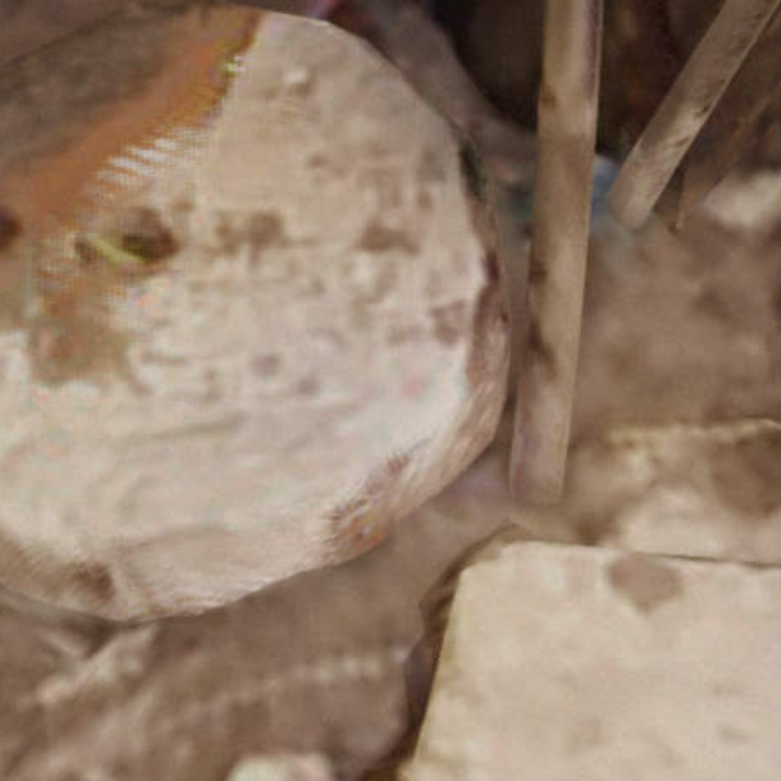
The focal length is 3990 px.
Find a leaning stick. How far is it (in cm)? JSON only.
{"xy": [572, 76], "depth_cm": 176.3}
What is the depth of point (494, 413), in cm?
182.5
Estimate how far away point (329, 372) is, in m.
1.770
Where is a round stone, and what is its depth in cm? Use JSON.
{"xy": [112, 262], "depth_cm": 180.4}
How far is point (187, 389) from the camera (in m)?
1.765
